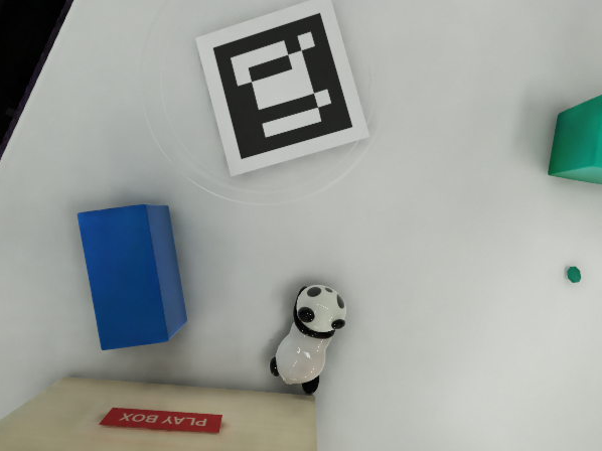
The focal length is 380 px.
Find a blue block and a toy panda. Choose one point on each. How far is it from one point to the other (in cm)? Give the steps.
Blue block: pixel (137, 307), depth ≈ 16.3 cm
Toy panda: pixel (307, 328), depth ≈ 17.6 cm
Gap in the image plane ≈ 7.4 cm
Depth gap = 17.6 − 16.3 = 1.3 cm
Straight-line distance = √(gap in the image plane² + depth gap²) = √(7.4² + 1.3²) = 7.5 cm
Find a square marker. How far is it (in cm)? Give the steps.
Position in the image: (280, 91)
Opposite edges: (138, 78), (389, 78)
Size in the image = 389 − 138 = 251 px
Actual size ≈ 11.8 cm
Depth = focal length × actual size / size in the image = 380 × 11.8 / 251 = 17.9 cm
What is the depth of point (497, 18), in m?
0.182
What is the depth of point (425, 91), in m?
0.185
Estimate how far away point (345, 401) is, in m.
0.196
